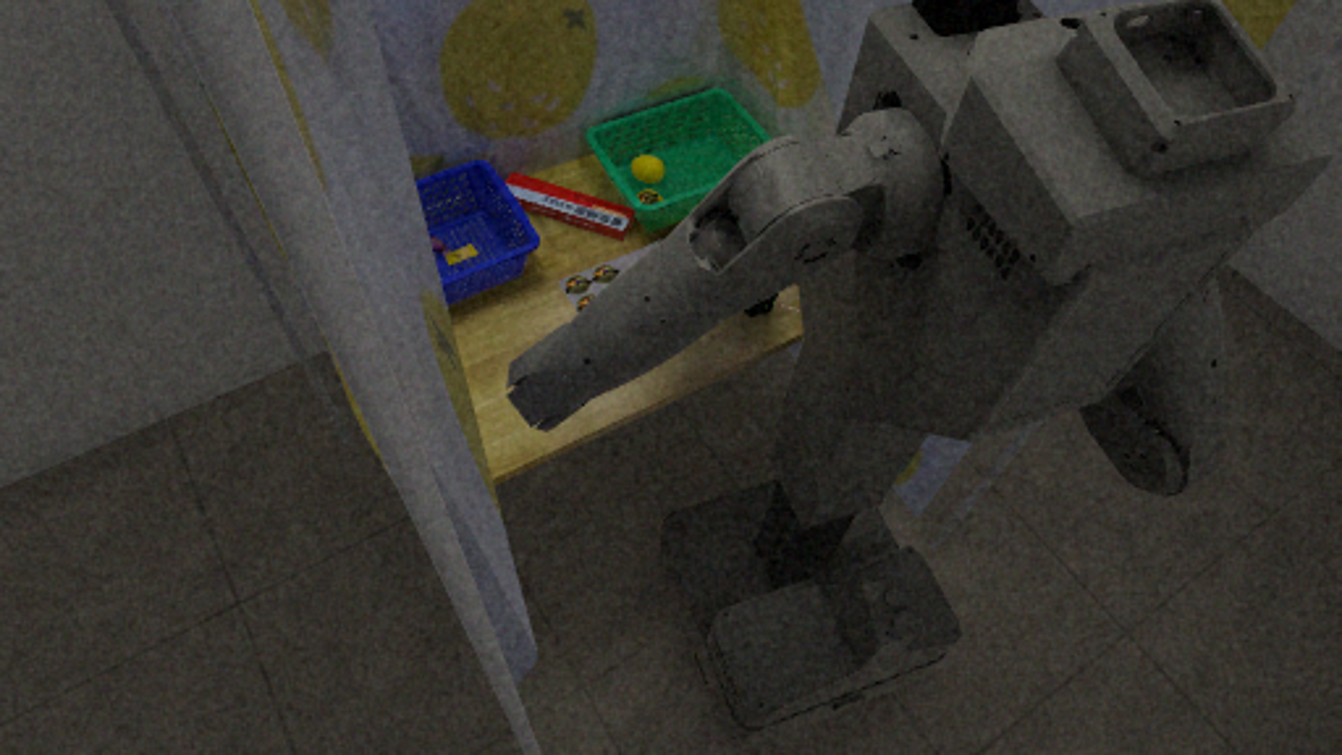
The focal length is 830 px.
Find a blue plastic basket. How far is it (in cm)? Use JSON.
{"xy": [491, 234], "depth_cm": 168.4}
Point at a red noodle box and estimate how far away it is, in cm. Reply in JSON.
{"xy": [570, 213], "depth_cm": 169.2}
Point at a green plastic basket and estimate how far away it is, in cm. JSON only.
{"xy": [685, 163], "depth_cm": 183.3}
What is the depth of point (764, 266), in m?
0.840
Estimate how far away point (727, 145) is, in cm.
185.7
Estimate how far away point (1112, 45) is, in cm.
63.2
